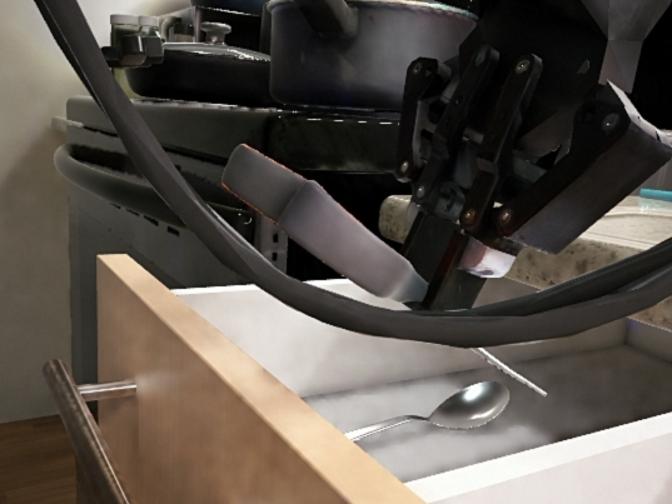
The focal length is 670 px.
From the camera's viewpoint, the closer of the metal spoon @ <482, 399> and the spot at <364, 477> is the spot at <364, 477>.
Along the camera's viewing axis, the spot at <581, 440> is 24 centimetres out.
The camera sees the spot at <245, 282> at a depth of 50 centimetres.
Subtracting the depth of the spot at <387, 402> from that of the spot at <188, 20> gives 114 centimetres.
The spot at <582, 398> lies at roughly 48 centimetres from the camera.
